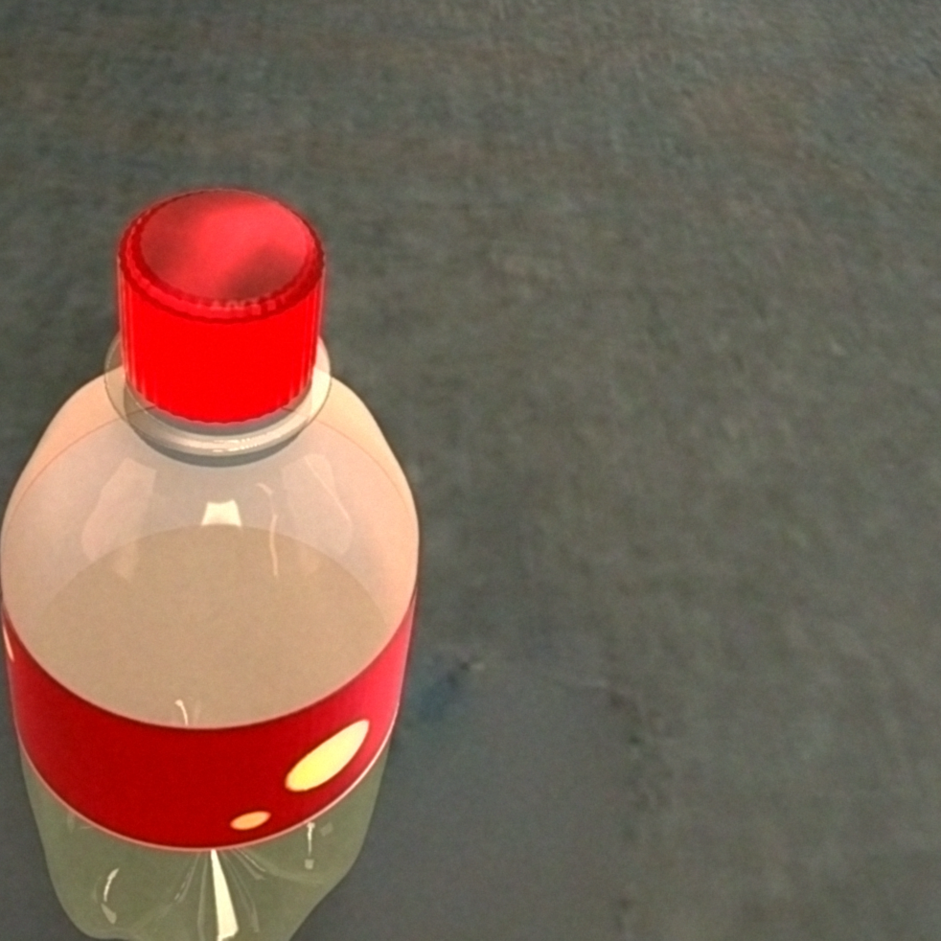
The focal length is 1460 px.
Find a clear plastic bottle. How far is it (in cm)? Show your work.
Position in the image: (208, 583)
Edges: (3, 632), (407, 642)
Size in the image = √((407 - 3)² + (642 - 632)²) = 404 px
Real size ≈ 5.2 cm
Depth = focal length × real size / size in the image = 1460 × 5.2 / 404 = 18.8 cm
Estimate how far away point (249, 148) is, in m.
0.41
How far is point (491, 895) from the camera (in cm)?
26.6
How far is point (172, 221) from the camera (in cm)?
16.4
